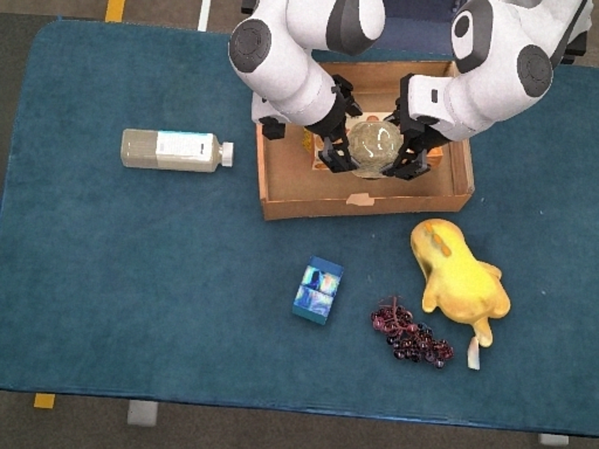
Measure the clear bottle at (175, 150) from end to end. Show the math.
Real size ~ 18.0 cm
Edges: (120, 147), (222, 153)
Size in pixels = sqrt((222 - 120)**2 + (153 - 147)**2) = 102 px
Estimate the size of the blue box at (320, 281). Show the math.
Real size ~ 10.7 cm
Edges: (307, 319), (328, 260)
Size in pixels = sqrt((328 - 307)**2 + (319 - 260)**2) = 63 px
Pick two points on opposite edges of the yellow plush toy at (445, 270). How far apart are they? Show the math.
Real size ~ 20.8 cm
Edges: (413, 229), (488, 324)
Size in pixels = sqrt((488 - 413)**2 + (324 - 229)**2) = 121 px
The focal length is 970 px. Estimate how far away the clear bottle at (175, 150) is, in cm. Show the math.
Distance from the camera = focal length * real size / size in pixels = 970 * 18.0 / 102 = 171.2 cm
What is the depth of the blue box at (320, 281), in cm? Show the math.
Distance from the camera = focal length * real size / size in pixels = 970 * 10.7 / 63 = 164.7 cm
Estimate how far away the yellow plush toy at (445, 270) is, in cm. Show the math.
Distance from the camera = focal length * real size / size in pixels = 970 * 20.8 / 121 = 166.7 cm
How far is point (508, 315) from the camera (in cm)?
170.9
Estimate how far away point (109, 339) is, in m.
1.664
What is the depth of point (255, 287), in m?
1.706
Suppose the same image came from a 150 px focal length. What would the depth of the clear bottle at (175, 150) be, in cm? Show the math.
Distance from the camera = focal length * real size / size in pixels = 150 * 18.0 / 102 = 26.5 cm
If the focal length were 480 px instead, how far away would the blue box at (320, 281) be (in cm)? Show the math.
Distance from the camera = focal length * real size / size in pixels = 480 * 10.7 / 63 = 81.5 cm
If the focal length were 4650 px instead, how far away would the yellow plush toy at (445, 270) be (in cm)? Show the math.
Distance from the camera = focal length * real size / size in pixels = 4650 * 20.8 / 121 = 799.3 cm
